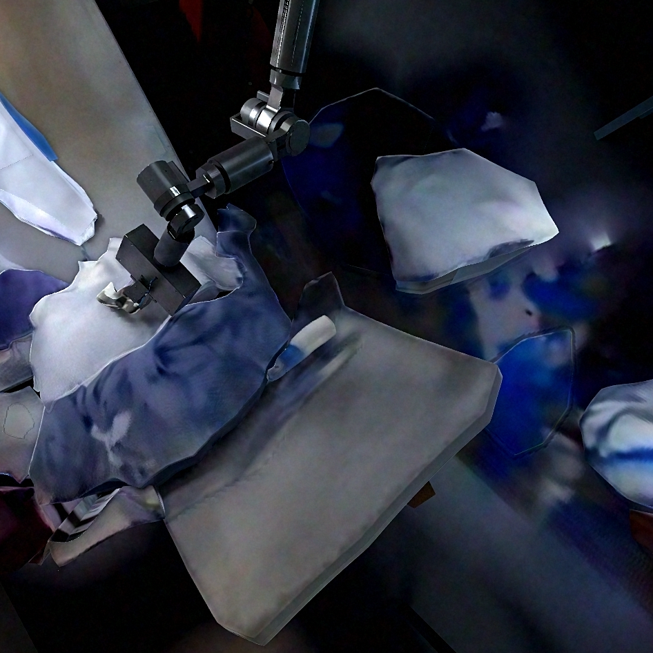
> Quick one: depth of the white blue tube at column 305, row 339?
~111.8 cm
> Quick one: depth of the surface at column 154, row 43?
~161.4 cm
> Quick one: depth of the surface at column 364, row 366?
~112.3 cm
> Quick one: depth of the surface at column 134, row 337?
~103.2 cm
> Quick one: depth of the surface at column 240, row 420?
~114.2 cm
> Quick one: depth of the surface at column 402, row 420?
~94.5 cm
> Quick one: depth of the surface at column 317, row 434?
~103.0 cm
